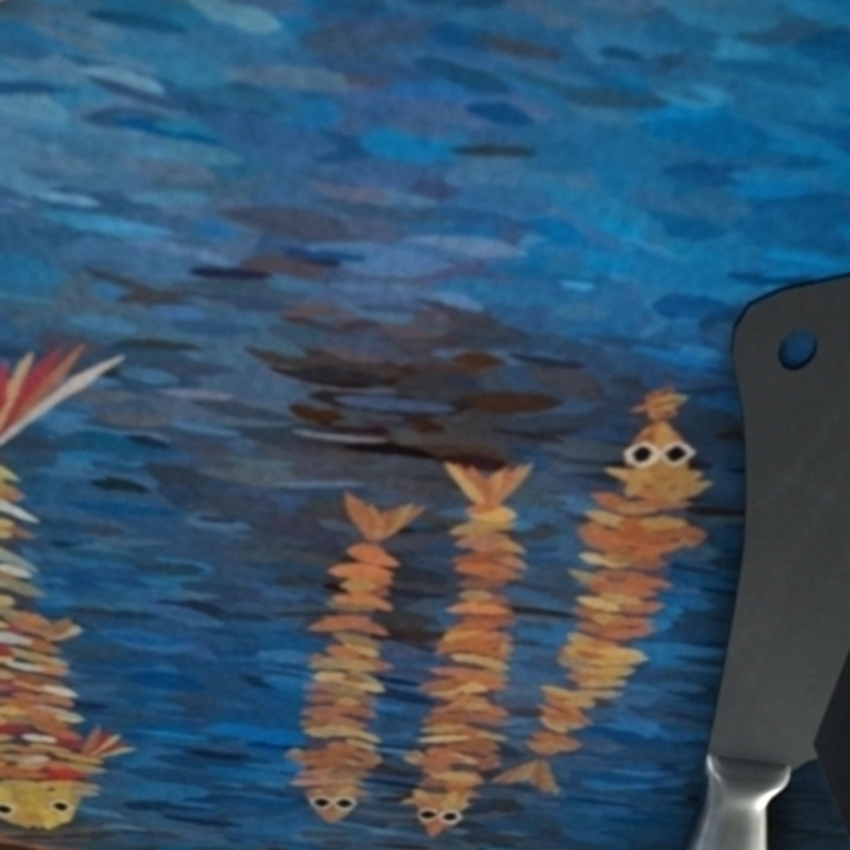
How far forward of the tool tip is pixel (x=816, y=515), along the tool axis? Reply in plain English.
Roughly 9.7 cm.
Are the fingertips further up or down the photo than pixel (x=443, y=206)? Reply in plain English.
In the photo, the fingertips appear further down.
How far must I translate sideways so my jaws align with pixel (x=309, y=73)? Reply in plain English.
For pixel (x=309, y=73): 2.0 cm left.
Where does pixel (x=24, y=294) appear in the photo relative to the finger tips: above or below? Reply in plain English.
Pixel (x=24, y=294) appears above the finger tips in the photo.
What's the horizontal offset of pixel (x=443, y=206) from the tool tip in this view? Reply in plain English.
Approximately 0.6 cm right.
